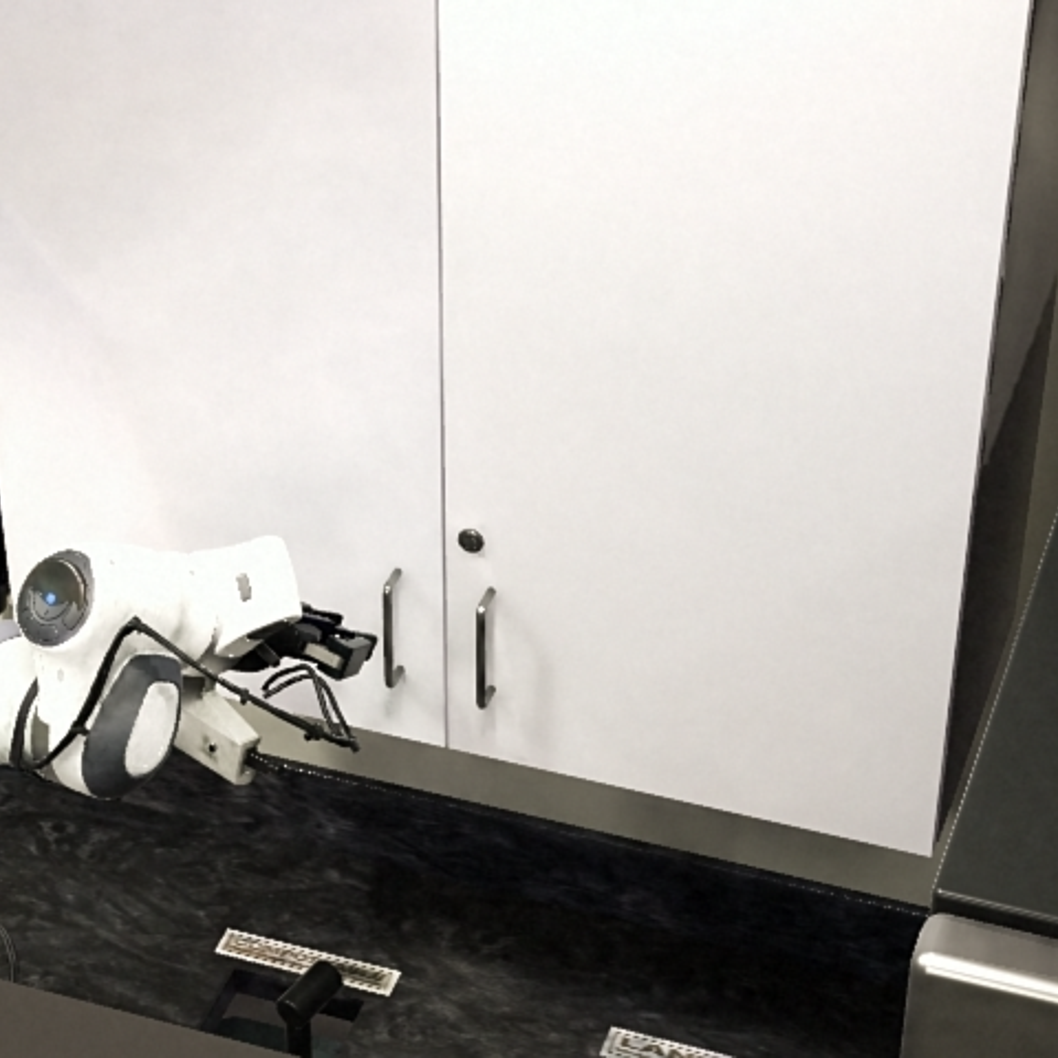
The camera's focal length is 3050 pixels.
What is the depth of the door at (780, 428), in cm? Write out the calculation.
Physical span ≈ 41.4 cm
Edges: (445, 428), (984, 428)
Apparent span = 984 - 445 = 539 px
Distance from the camera = focal length × physical span / apparent span = 3050 × 41.4 / 539 = 234.3 cm
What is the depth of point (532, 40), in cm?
211.4
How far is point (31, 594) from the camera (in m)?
2.135
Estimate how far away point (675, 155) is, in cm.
212.6
